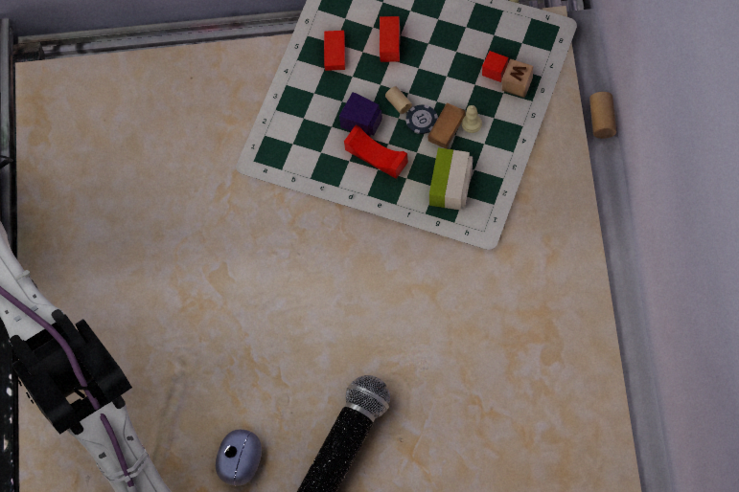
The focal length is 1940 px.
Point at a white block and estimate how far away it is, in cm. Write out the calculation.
Pixel: (456, 198)
Edge pixels: (453, 208), (464, 151)
Apparent size = sqrt((464 - 453)**2 + (208 - 151)**2) = 58 px
Actual size ~ 7.0 cm
Depth = focal length * actual size / apparent size = 1940 * 7.0 / 58 = 234.1 cm
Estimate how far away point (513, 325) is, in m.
2.279
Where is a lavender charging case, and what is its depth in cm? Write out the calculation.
Pixel: (241, 453)
Edge pixels: (229, 484), (247, 430)
Apparent size = sqrt((247 - 229)**2 + (484 - 430)**2) = 57 px
Actual size ~ 6.4 cm
Depth = focal length * actual size / apparent size = 1940 * 6.4 / 57 = 217.8 cm
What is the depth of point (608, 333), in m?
2.269
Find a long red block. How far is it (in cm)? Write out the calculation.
Pixel: (385, 55)
Edge pixels: (389, 16), (389, 62)
Apparent size = 62 - 16 = 46 px
Actual size ~ 5.8 cm
Depth = focal length * actual size / apparent size = 1940 * 5.8 / 46 = 244.6 cm
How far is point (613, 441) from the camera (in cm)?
221.2
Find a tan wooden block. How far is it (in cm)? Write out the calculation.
Pixel: (445, 137)
Edge pixels: (436, 144), (457, 107)
Apparent size = sqrt((457 - 436)**2 + (144 - 107)**2) = 43 px
Actual size ~ 5.4 cm
Depth = focal length * actual size / apparent size = 1940 * 5.4 / 43 = 243.6 cm
